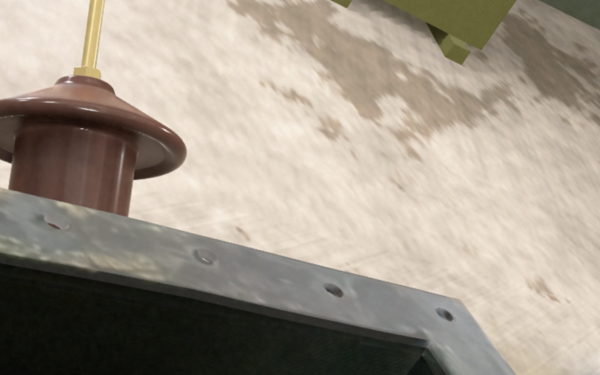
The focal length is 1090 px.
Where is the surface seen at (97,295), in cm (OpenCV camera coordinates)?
(-7.4, 3.9, 40.3)

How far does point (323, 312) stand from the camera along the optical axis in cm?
45.6

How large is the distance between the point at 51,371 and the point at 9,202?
2.63 inches

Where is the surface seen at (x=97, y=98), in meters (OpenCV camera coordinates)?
(-0.108, -0.047, 0.596)

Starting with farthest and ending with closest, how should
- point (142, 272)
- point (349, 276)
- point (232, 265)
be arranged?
1. point (349, 276)
2. point (232, 265)
3. point (142, 272)

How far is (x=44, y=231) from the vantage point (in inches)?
15.78

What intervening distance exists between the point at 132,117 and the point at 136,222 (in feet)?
0.53

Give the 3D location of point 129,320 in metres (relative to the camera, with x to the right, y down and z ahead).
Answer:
(-0.064, 0.050, 0.416)

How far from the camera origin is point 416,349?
488mm

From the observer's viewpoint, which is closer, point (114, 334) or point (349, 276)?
point (114, 334)

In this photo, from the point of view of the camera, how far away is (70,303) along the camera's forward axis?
15.81 inches

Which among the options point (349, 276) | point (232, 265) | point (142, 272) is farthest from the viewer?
point (349, 276)

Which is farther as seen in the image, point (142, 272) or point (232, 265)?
point (232, 265)

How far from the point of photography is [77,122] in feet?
1.97

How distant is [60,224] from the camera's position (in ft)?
1.36

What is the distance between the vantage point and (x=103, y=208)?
60.2cm

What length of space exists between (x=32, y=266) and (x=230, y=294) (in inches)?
3.13

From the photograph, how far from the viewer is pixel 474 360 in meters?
0.49

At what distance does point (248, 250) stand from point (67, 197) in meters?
0.16

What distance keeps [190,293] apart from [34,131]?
0.23 m

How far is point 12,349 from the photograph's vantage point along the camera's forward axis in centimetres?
40.7

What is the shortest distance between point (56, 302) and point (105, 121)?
20.2cm
